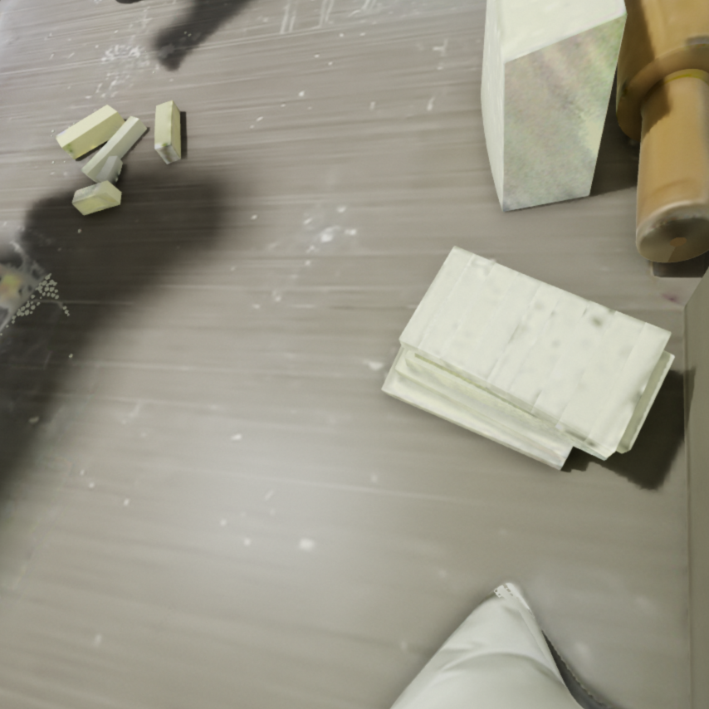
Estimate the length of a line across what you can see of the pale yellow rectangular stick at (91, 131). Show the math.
Real size ≈ 4.8 cm
Endpoints: (63, 149), (119, 115)
Apparent size = √((119 - 63)² + (149 - 115)²) = 66 px
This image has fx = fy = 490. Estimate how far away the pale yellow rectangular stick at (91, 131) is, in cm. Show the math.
Depth = focal length · real size / apparent size = 490 · 4.8 / 66 = 35.6 cm
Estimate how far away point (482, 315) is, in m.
0.199
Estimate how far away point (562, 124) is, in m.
0.215
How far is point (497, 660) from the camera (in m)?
0.173
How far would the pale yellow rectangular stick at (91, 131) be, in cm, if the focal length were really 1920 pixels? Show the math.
Depth = focal length · real size / apparent size = 1920 · 4.8 / 66 = 139.6 cm
